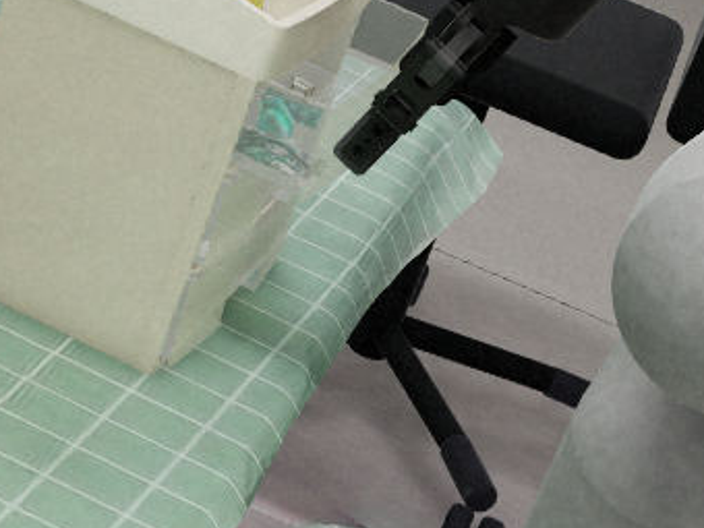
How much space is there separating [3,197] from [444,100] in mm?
260

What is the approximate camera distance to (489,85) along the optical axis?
9.181 ft

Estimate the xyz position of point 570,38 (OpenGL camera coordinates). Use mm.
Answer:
(247, 255, -2931)

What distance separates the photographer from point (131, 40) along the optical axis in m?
1.383

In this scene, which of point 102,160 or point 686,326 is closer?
point 686,326

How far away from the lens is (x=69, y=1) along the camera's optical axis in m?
1.386

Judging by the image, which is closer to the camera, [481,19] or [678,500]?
[678,500]

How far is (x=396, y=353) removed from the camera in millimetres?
2961

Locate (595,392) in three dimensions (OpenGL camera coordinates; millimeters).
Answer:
(101, -53, -1082)

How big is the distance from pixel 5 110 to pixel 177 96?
0.102 meters

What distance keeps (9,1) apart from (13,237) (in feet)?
0.446

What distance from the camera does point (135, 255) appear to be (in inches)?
56.10

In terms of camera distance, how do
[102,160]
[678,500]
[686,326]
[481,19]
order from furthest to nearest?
[102,160] > [481,19] > [678,500] > [686,326]

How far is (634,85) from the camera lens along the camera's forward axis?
9.394 ft

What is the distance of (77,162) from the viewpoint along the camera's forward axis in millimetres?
1416

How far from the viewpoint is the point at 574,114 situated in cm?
278.9

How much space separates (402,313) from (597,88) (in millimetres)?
370

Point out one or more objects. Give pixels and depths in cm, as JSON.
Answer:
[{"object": "white organizer", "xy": [183, 166], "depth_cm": 139.8}]
